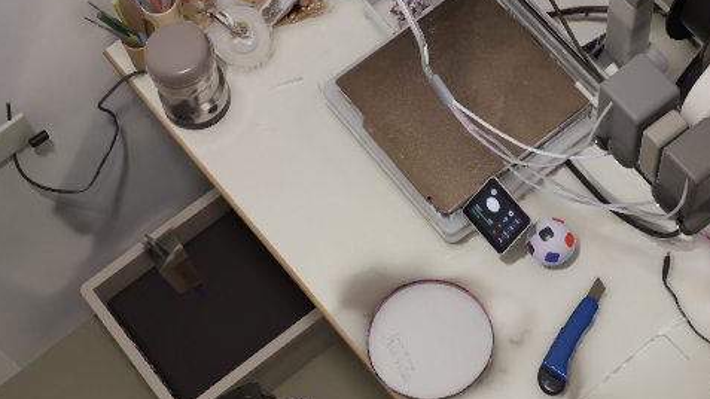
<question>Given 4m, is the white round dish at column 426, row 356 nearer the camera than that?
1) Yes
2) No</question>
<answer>1)</answer>
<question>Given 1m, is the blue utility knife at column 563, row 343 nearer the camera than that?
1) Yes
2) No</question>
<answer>2)</answer>
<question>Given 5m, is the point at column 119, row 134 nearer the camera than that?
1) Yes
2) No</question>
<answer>1)</answer>
